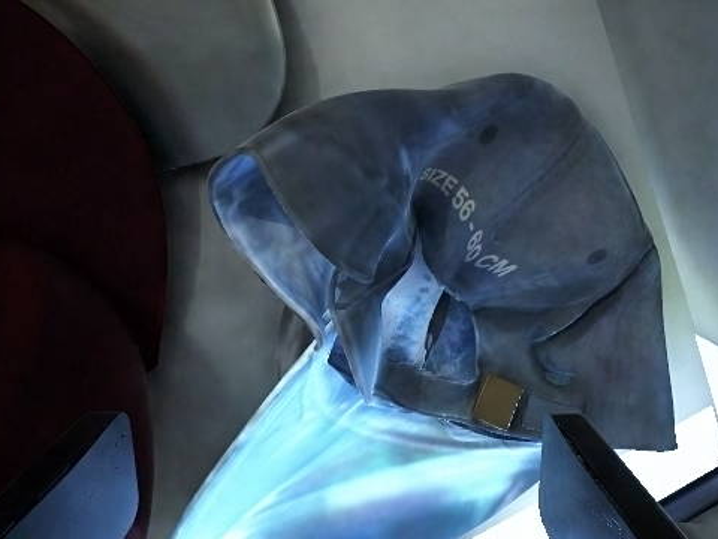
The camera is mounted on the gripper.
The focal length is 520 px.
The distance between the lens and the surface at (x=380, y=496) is 25.3cm.
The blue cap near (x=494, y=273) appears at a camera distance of 20.6cm.
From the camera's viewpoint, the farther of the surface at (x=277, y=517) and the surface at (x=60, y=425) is the surface at (x=277, y=517).
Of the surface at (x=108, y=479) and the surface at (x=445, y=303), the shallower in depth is the surface at (x=108, y=479).
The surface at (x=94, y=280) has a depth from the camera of 19.4cm.
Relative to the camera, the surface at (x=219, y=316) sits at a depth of 22.4cm.
